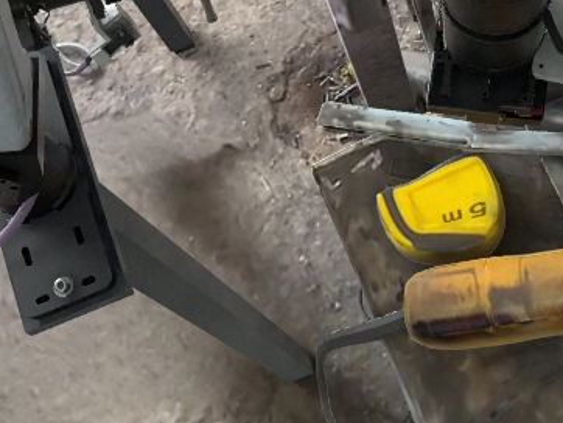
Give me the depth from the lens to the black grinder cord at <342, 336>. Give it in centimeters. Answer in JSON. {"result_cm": 81.5}
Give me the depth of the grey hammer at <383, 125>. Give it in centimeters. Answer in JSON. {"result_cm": 79.5}
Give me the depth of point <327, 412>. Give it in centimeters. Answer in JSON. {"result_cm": 92.3}
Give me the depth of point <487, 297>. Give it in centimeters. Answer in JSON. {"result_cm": 71.3}
